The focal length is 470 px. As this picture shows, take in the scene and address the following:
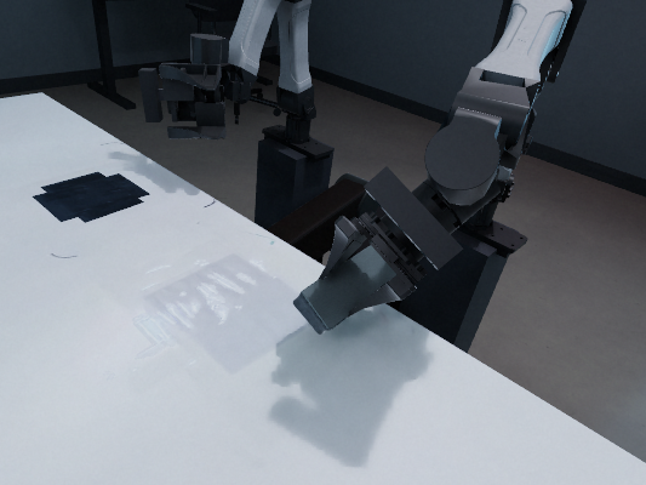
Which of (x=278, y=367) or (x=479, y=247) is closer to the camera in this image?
(x=278, y=367)

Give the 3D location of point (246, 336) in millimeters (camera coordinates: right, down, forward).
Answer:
(-90, 110, 544)

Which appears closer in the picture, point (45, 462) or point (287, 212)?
point (45, 462)

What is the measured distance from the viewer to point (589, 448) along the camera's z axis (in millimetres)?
481

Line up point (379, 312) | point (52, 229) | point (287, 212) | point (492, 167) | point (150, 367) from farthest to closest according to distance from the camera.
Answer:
1. point (287, 212)
2. point (52, 229)
3. point (379, 312)
4. point (150, 367)
5. point (492, 167)

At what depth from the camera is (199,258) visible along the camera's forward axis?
2.147 ft

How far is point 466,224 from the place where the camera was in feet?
3.04

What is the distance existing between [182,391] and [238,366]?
64mm

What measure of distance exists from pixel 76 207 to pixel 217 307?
0.33m

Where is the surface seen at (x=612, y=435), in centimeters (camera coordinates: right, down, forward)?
(86.1, 57.6, 143.4)

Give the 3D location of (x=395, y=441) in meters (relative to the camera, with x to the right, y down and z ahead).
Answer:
(0.070, 0.193, 0.456)

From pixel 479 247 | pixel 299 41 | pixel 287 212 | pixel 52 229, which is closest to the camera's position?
pixel 52 229

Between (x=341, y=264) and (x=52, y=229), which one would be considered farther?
(x=52, y=229)

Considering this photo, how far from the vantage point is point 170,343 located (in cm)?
51.9

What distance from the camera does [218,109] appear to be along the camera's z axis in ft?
2.63

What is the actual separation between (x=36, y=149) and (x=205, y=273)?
1.677 ft

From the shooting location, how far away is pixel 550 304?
193.2 centimetres

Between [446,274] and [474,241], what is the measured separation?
87 mm

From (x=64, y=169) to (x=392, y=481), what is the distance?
75.0 centimetres

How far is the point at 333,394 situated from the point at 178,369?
16.7 centimetres

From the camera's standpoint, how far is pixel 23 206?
0.71 metres

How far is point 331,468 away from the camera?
0.42 m

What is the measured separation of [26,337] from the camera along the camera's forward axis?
1.634 feet
